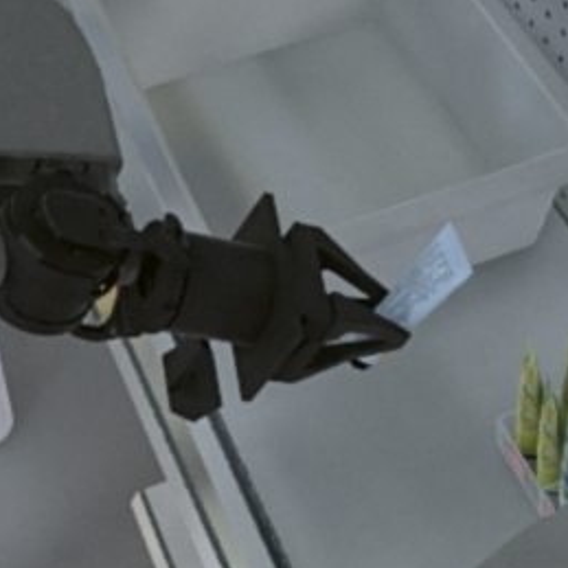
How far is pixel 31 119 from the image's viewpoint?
0.69 meters

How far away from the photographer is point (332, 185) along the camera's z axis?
1151 millimetres

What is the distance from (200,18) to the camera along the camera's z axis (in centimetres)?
124.2

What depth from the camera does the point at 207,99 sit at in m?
1.24

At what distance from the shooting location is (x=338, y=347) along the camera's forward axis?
77.4cm

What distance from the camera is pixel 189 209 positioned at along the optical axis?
3.211 feet

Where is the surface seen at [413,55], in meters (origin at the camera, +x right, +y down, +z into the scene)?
(0.122, -0.212, 1.243)

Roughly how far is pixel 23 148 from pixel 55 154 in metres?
0.02

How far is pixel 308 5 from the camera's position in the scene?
1270mm

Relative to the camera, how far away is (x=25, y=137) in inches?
26.98

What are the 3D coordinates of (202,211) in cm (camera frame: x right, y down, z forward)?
(-7.0, -6.2, 114.5)

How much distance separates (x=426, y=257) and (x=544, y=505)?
0.24m
